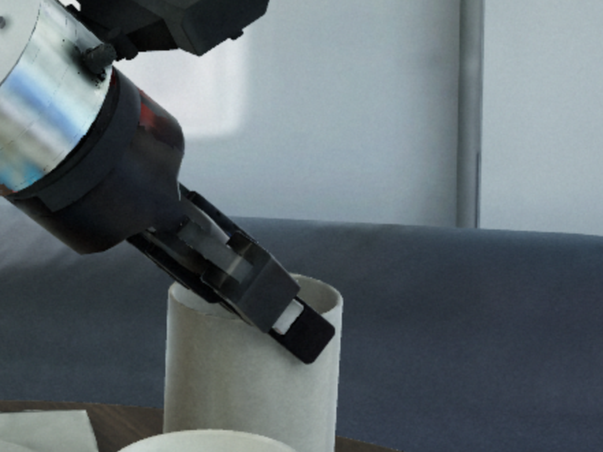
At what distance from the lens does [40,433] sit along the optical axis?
2.082m

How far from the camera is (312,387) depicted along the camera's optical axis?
1.904m

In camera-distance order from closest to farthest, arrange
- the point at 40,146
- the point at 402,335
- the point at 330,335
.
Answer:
1. the point at 40,146
2. the point at 330,335
3. the point at 402,335

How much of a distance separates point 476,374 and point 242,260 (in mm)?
1178

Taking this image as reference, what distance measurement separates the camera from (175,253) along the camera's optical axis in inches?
71.32

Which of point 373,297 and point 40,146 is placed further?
point 373,297

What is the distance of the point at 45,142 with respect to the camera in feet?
5.773

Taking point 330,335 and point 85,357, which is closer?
point 330,335

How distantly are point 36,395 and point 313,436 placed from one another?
112.1cm

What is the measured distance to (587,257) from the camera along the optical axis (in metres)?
3.130

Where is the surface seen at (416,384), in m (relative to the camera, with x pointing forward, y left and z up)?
(2.970, -0.081, -0.112)

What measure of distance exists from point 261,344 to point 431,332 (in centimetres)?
111.6

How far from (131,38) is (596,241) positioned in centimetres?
141.6

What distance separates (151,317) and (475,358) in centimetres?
24.0

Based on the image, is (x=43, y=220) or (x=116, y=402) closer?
(x=43, y=220)

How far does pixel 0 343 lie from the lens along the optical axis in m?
3.027

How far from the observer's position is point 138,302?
120.14 inches

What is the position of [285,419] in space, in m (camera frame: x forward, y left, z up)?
(1.901, 0.007, -0.088)

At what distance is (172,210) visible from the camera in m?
1.804

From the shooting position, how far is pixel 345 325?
3.010 meters

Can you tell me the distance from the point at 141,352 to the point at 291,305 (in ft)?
3.782

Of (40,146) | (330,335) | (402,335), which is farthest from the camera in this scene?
(402,335)

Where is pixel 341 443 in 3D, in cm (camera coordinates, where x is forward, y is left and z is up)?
(208.0, -2.0, -10.8)
